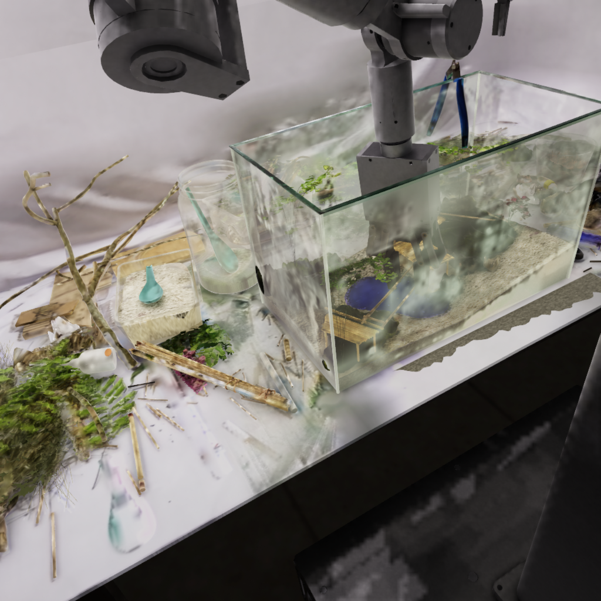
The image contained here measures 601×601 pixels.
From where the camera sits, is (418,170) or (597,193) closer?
(418,170)

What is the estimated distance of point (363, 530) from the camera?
729 millimetres

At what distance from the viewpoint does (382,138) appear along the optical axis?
58.8 cm

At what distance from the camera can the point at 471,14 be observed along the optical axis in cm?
46.7

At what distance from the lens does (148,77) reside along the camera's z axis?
28.8 centimetres

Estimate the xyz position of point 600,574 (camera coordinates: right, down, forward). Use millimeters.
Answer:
(275, 251, 470)

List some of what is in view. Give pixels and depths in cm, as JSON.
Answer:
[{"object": "bare tree branch", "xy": [104, 324], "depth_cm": 78.6}, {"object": "blue pliers", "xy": [451, 71], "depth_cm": 78.9}, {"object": "green leaves", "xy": [212, 337], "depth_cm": 77.1}]

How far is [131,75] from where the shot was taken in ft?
0.947

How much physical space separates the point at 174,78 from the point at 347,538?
64.6 centimetres

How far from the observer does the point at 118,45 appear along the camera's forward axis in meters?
0.260

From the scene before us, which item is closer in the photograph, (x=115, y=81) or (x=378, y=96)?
(x=115, y=81)

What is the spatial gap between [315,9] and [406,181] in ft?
0.658

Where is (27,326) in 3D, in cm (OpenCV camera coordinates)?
(-45.6, 4.3, 85.5)

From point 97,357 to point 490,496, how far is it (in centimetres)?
60.3

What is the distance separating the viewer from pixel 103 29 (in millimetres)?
260

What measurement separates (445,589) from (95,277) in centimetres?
68.4

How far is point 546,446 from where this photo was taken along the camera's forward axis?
0.802m

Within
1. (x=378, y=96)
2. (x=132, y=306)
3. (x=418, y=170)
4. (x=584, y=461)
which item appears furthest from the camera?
(x=132, y=306)
